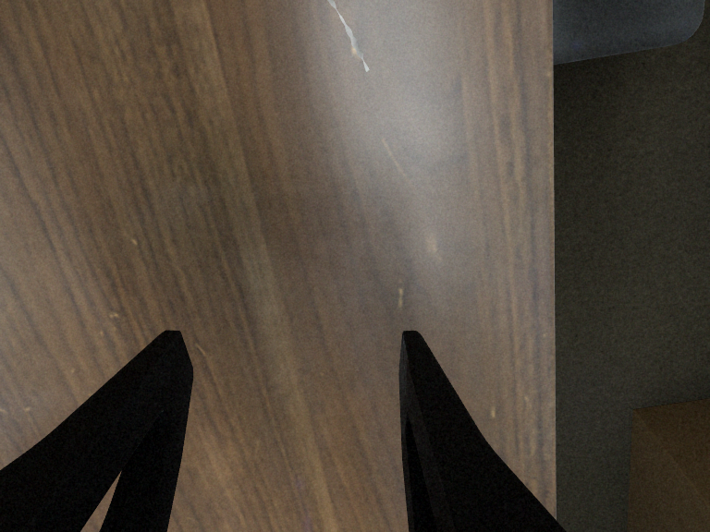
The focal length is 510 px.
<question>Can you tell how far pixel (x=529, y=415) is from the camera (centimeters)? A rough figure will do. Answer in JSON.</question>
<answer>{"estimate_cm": 23}</answer>
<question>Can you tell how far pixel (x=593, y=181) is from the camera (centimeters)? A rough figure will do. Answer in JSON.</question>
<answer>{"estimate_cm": 108}</answer>
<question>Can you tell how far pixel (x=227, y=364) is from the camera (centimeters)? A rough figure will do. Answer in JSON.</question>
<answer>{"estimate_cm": 21}</answer>
